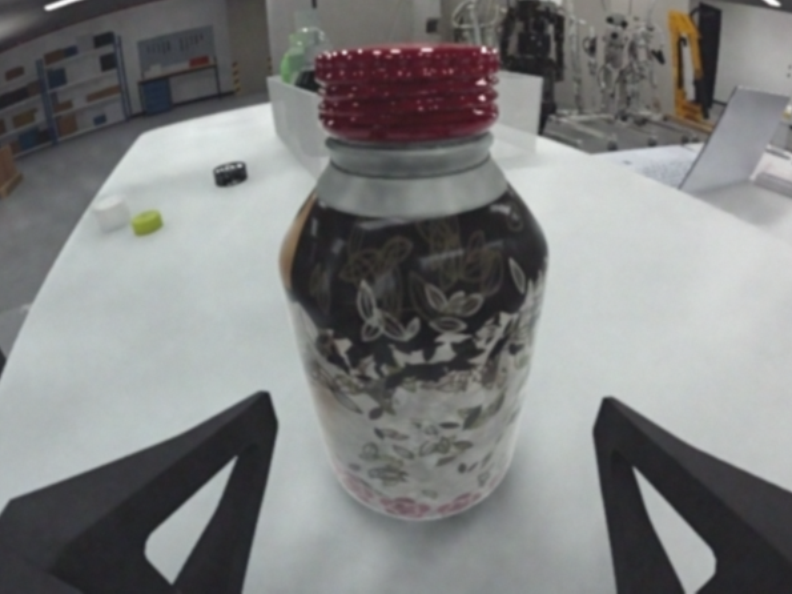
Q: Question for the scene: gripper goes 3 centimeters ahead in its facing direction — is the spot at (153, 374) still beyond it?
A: yes
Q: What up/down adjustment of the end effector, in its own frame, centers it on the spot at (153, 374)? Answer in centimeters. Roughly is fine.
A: down by 4 centimeters
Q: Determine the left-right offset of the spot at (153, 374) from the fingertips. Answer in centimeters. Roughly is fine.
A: left by 14 centimeters
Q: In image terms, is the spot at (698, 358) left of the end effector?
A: no
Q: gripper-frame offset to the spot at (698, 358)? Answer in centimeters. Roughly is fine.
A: right by 13 centimeters, down by 4 centimeters, forward by 7 centimeters
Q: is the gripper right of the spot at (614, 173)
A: no
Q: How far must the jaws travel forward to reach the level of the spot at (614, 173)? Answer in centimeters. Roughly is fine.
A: 36 centimeters
